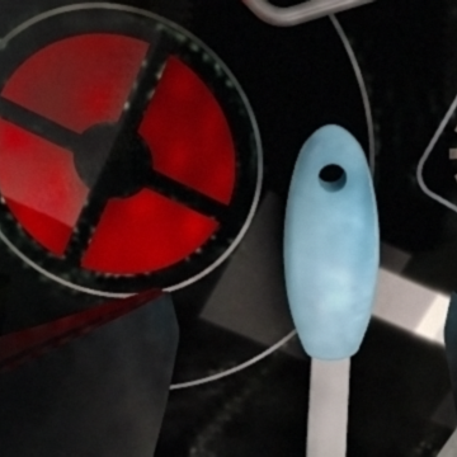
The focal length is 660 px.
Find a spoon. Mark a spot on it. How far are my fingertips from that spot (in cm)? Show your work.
Where the fingertips would meet: at (311, 309), depth ≈ 11.0 cm
Spoon: at (329, 331), depth ≈ 13.8 cm
Forward = object depth - fingertip depth = 13.8 - 11.0 = 2.8 cm
Right of the fingertips ≈ 0.3 cm
Down from the fingertips ≈ 0.8 cm
Distance = sqrt(forward^2 + right^2 + down^2) = sqrt(2.8^2 + 0.3^2 + 0.8^2) = 2.9 cm
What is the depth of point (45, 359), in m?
0.061
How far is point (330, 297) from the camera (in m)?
0.134
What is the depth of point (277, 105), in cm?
13.3
